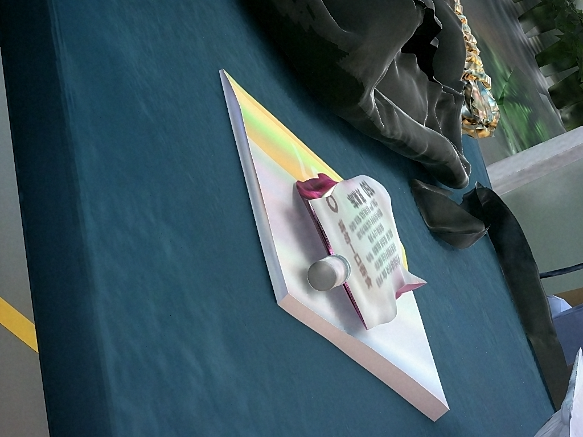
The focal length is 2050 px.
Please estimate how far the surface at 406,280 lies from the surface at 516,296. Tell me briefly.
About 0.39 m, straight-line.
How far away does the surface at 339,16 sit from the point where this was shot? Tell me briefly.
1.25 m from the camera.
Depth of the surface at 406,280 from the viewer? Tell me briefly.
Looks like 1.20 m.
